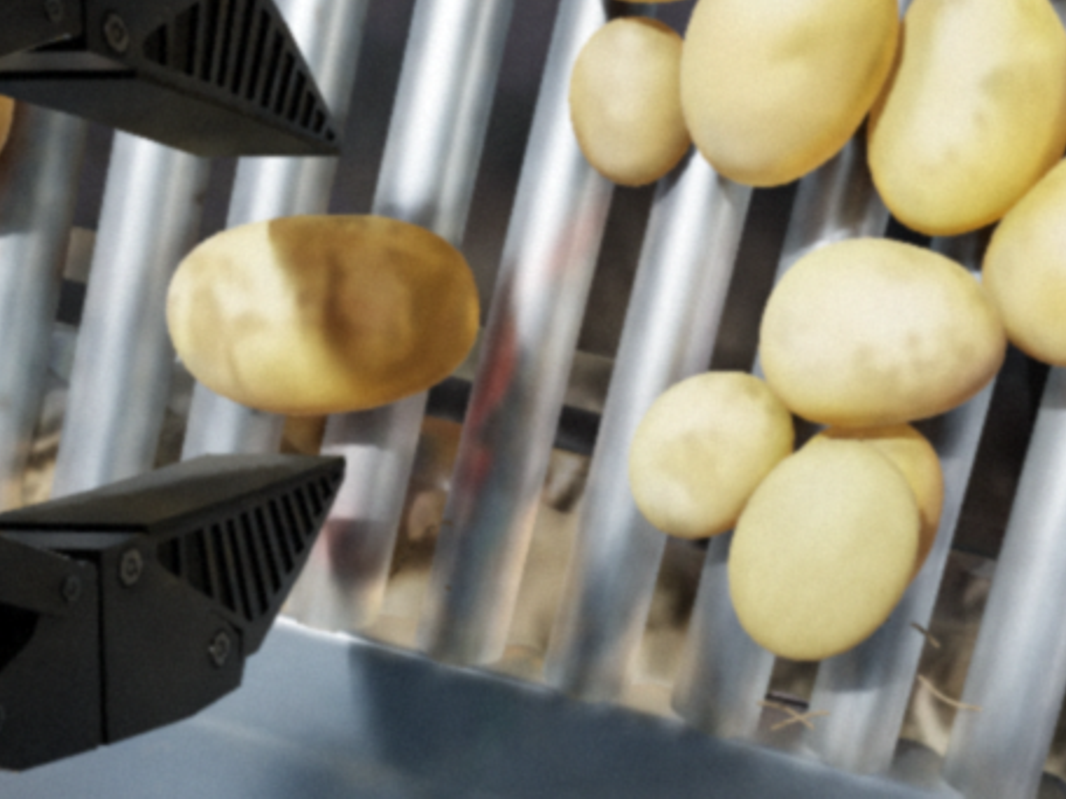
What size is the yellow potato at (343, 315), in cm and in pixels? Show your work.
Real span: about 6.6 cm
Edges: (165, 315), (478, 315)
Span in pixels = 478 - 165 = 313 px
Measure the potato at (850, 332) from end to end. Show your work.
Real span: about 4.6 cm
Edges: (759, 332), (1005, 332)
Span in pixels = 1005 - 759 = 246 px
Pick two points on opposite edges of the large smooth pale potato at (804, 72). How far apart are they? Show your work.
Real span: about 3.8 cm
Edges: (680, 72), (888, 72)
Span in pixels = 888 - 680 = 208 px
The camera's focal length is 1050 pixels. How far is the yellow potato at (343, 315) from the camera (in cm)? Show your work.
Depth = focal length * real span / span in pixels = 1050 * 6.6 / 313 = 22.1 cm
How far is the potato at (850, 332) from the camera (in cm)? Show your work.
Depth = focal length * real span / span in pixels = 1050 * 4.6 / 246 = 19.6 cm
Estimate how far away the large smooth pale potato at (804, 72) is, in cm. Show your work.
Depth = focal length * real span / span in pixels = 1050 * 3.8 / 208 = 19.2 cm
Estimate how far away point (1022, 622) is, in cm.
22.8
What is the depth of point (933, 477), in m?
0.212
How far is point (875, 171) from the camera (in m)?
0.204
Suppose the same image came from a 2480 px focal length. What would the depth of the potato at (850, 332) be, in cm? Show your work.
Depth = focal length * real span / span in pixels = 2480 * 4.6 / 246 = 46.4 cm
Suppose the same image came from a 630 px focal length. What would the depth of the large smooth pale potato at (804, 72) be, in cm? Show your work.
Depth = focal length * real span / span in pixels = 630 * 3.8 / 208 = 11.5 cm
